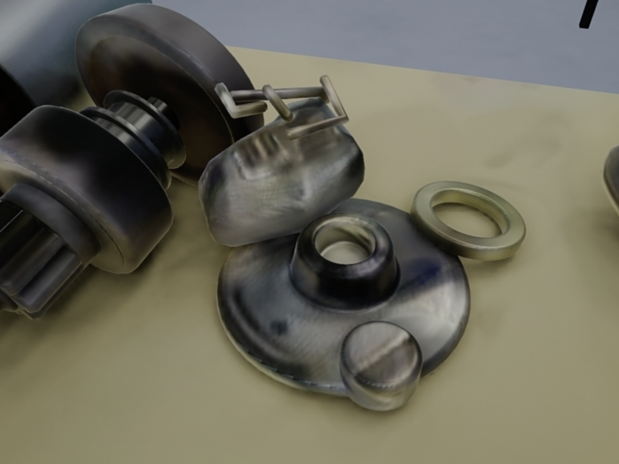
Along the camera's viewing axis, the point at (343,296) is 148 mm out.
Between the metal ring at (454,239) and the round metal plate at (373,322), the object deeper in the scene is the metal ring.
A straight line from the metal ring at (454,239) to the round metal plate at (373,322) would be 40 mm long.
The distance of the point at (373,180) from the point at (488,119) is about 64 mm.
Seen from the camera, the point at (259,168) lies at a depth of 149 mm.
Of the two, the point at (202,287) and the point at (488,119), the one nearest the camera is the point at (202,287).
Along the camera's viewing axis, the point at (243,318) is 151 mm out.
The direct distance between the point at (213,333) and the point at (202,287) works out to 17 mm.
